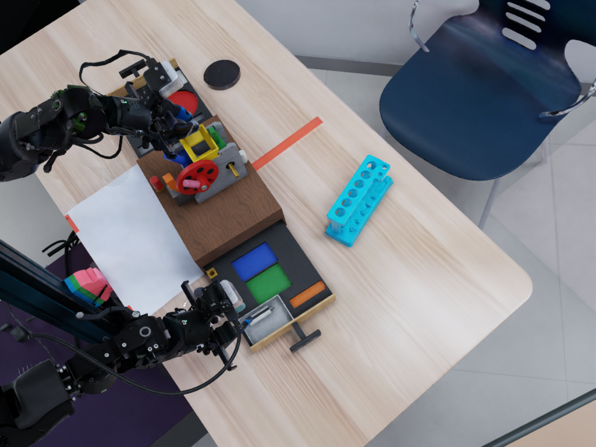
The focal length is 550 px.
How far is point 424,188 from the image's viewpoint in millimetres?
1072

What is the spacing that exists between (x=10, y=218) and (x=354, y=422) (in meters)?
1.626

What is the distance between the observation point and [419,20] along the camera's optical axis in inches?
71.88

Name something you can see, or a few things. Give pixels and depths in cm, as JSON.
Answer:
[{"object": "flywheel", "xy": [197, 171], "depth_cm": 92.0}, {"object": "hopper", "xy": [212, 152], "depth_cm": 92.1}, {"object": "blue test tube rack", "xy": [357, 204], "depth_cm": 99.5}]

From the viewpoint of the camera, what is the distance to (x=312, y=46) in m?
2.052

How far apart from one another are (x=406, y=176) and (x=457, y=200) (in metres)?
0.845

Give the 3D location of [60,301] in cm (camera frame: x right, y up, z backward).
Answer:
(-42.7, -13.9, -99.5)

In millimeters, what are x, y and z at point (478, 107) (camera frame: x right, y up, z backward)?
(489, 314, -1501)

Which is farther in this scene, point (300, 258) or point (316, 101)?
point (316, 101)

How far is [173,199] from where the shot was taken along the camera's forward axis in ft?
3.382

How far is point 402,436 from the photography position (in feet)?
5.218

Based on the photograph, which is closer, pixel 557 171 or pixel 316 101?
pixel 316 101

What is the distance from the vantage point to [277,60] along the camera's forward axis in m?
1.236

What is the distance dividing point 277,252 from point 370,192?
0.213 m

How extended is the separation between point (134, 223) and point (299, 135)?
1.240 ft

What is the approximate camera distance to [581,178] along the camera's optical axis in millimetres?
1849

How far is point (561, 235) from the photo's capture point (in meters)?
1.778

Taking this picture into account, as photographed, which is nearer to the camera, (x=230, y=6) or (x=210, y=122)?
(x=210, y=122)
